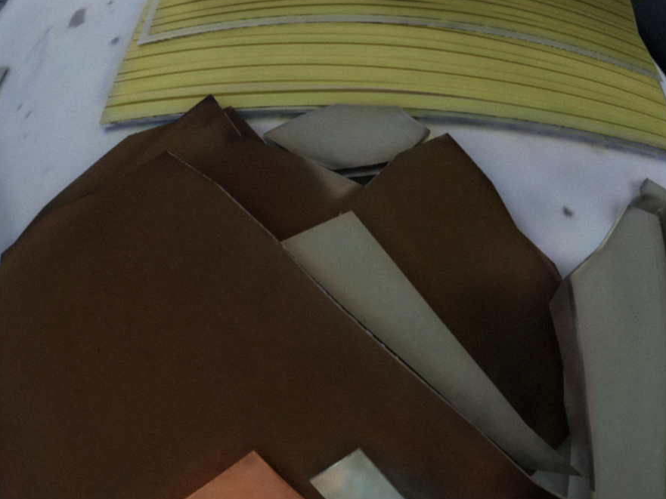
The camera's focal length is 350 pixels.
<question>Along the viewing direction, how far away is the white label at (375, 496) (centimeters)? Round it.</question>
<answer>12</answer>
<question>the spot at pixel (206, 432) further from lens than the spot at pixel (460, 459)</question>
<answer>yes</answer>
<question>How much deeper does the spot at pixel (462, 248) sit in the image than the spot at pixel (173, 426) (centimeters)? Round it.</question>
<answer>7</answer>
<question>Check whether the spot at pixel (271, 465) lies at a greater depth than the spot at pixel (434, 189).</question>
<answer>no</answer>
